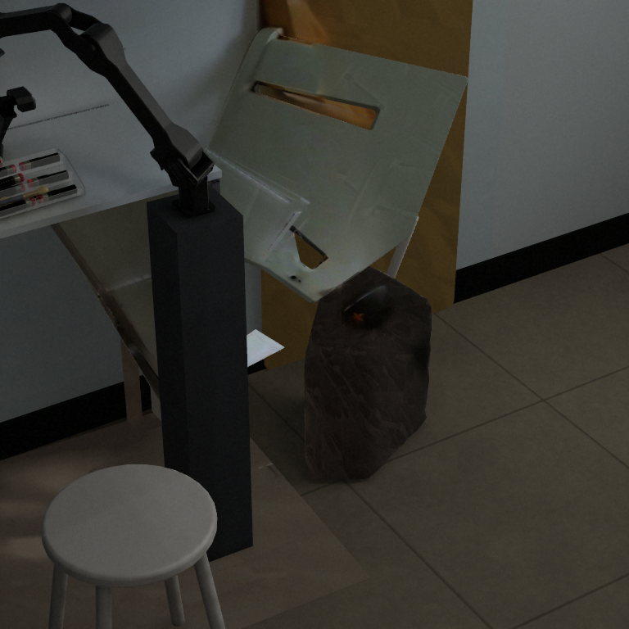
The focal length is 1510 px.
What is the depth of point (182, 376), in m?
3.035
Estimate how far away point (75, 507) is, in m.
2.774
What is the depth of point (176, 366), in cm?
305.0
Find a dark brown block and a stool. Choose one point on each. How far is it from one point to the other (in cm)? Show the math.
Dark brown block: pixel (365, 358), depth ≈ 335.6 cm
Stool: pixel (110, 542), depth ≈ 269.4 cm
Offset in the image plane ≈ 56.9 cm
Depth offset = 335.6 - 269.4 = 66.2 cm
Straight-line distance = √(offset in the image plane² + depth offset²) = √(56.9² + 66.2²) = 87.3 cm
